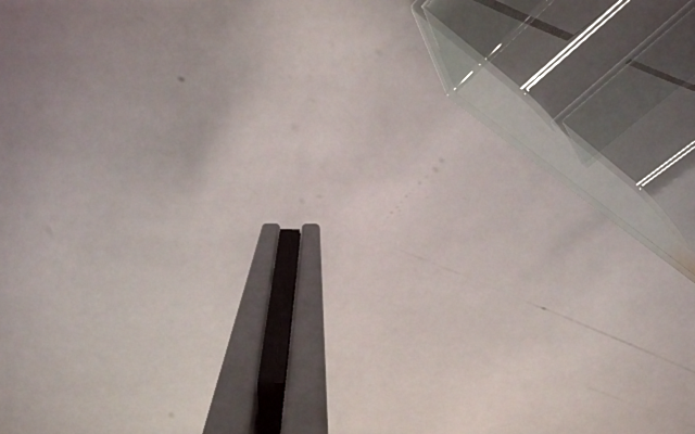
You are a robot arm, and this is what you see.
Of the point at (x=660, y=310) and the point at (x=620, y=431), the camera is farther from the point at (x=620, y=431).
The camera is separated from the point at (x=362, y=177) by 22.6 cm.
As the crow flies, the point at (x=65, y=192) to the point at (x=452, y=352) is 15.8 cm.
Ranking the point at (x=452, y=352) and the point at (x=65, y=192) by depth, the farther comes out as the point at (x=452, y=352).
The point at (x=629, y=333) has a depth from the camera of 29.9 cm.
